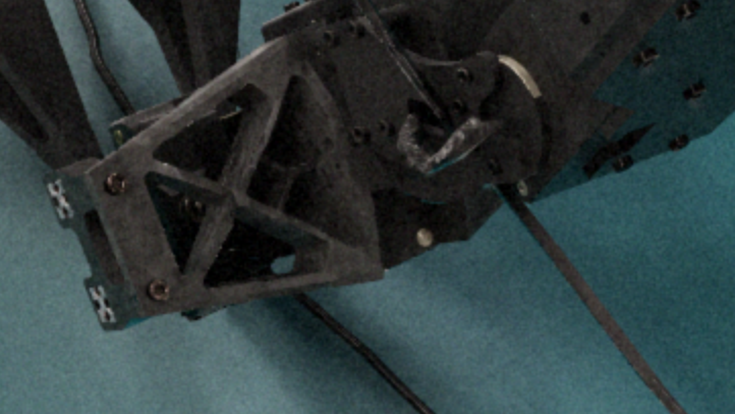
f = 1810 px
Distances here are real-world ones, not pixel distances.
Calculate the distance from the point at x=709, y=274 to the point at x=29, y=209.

22.7 cm

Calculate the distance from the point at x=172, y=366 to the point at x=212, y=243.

9.9 cm

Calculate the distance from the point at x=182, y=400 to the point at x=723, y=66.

24.2 cm

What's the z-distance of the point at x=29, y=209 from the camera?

60.4 cm

